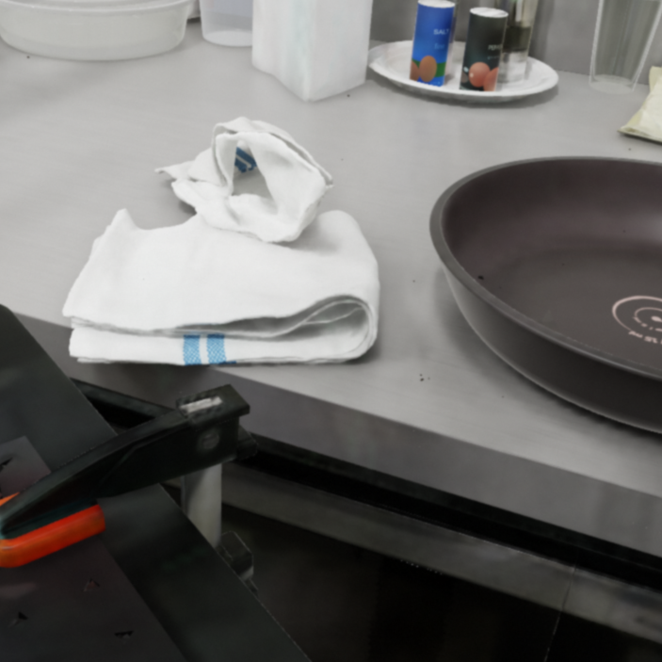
### Which of these is closer to the viewer: the black small shaker can near [488, 35] or the crumpled white dish cloth near [224, 179]? Return JSON.
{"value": "crumpled white dish cloth"}

### How do the clear glass near [621, 12] and the point at [314, 562] compare, which is closer to the camera? Return JSON.
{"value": "point at [314, 562]"}

### From the viewpoint of this shot, is the blue small shaker can near [434, 28] under 50 cm away? Return JSON.
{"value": false}

### What's the camera depth reading for the point at [476, 517]? Measure in centimeters. Return JSON.
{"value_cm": 56.3}

### Find the distance between the point at [91, 127] and the camera. Measure in centimeters. Return JSON.
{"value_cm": 81.5}

### From where this photo was taken, how far away is the point at [391, 329]? Measure in centimeters. Return JSON.
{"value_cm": 54.7}

### What is the distance between the camera and the point at [2, 415]? Measure in centimeters. Return JSON.
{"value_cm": 39.1}

